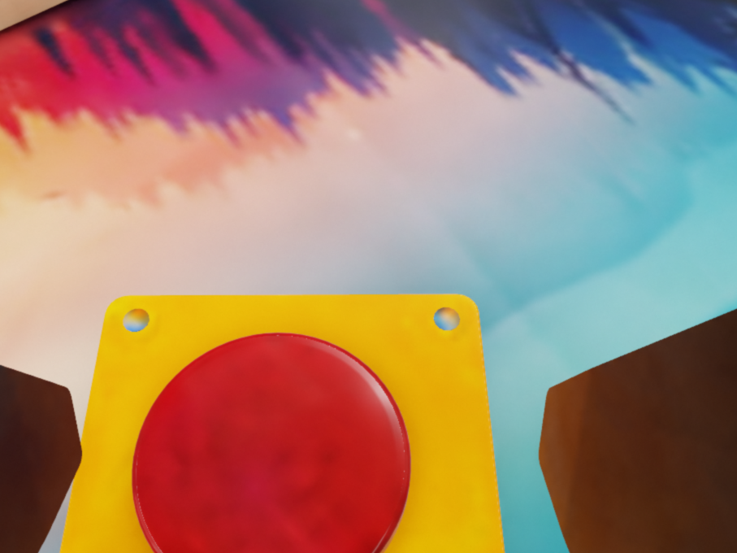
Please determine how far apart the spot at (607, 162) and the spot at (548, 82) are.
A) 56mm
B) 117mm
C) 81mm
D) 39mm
D
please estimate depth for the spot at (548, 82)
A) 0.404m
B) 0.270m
B
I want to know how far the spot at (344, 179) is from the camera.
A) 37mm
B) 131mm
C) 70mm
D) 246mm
D
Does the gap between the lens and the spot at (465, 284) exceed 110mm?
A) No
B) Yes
B
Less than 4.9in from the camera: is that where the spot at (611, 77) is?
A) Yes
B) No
B
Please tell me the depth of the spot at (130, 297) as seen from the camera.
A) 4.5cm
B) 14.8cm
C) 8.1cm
B
